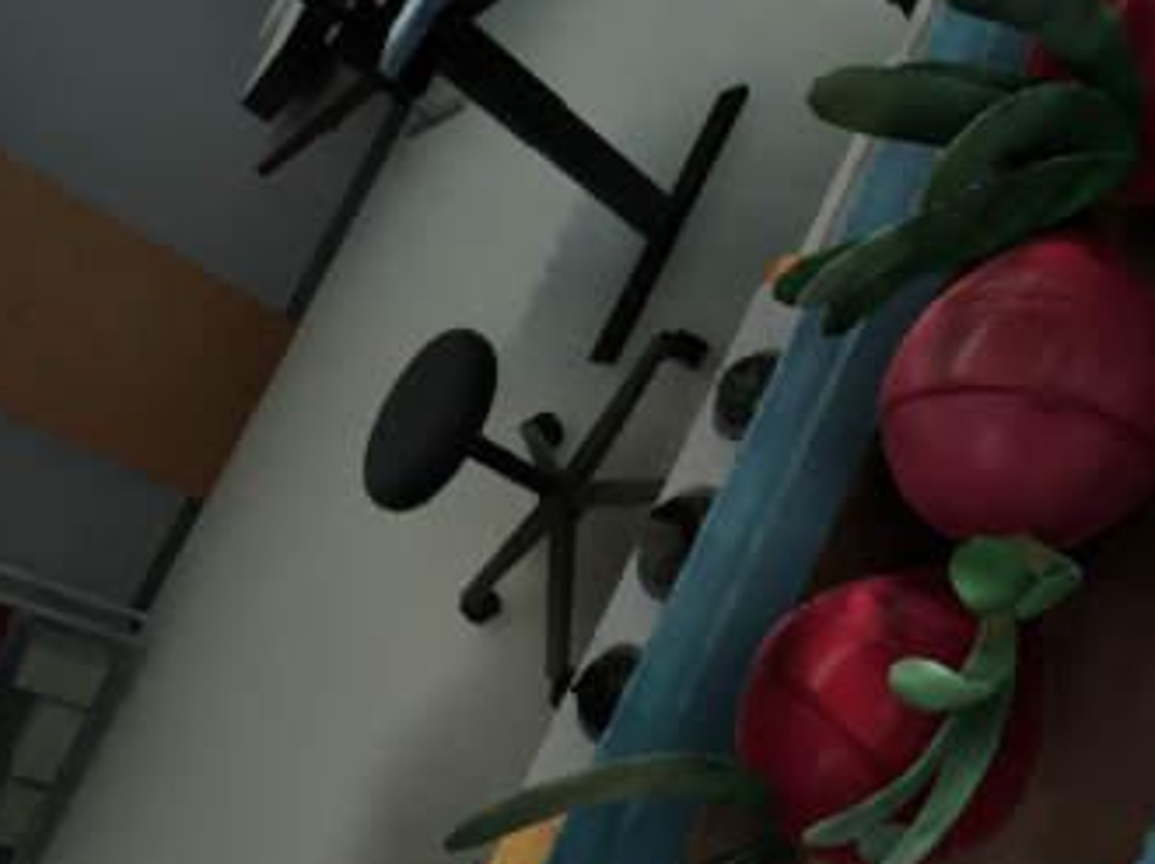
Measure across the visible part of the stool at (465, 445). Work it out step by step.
Actual size ≈ 37.2 cm
Edge pixels: (381, 406), (594, 506)
Size in pixels = √((594 - 381)² + (506 - 406)²) = 235 px
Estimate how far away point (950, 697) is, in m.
0.119
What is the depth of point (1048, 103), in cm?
13.1
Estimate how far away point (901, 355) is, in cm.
16.2
